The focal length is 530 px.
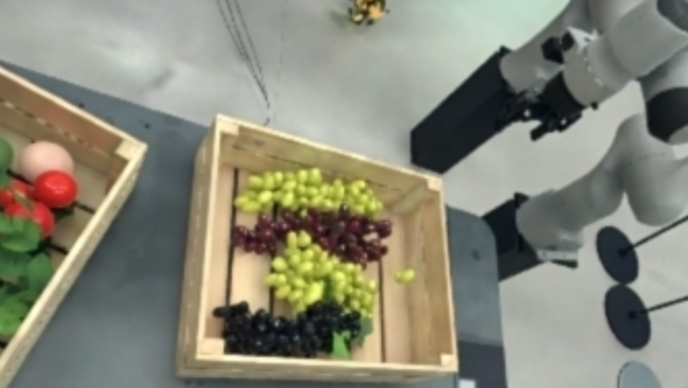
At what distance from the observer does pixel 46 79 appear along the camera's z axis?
3.073ft

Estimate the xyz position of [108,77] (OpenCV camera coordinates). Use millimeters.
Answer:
(-582, -280, 1525)

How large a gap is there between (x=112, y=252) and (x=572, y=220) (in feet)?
3.11

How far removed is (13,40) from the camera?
145.8cm

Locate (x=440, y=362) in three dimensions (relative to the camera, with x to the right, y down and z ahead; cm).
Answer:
(17.3, 29.2, 86.2)

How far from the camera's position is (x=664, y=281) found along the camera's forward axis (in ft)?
7.71

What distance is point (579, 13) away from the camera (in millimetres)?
1369

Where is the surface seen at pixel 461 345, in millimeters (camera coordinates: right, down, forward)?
(258, 326, 1065)

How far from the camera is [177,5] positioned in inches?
68.15

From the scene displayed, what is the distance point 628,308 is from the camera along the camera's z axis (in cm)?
210.5

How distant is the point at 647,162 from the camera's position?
101.9cm

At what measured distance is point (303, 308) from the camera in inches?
33.93

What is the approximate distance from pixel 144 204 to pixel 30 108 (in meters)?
0.20

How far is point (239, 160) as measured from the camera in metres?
0.98
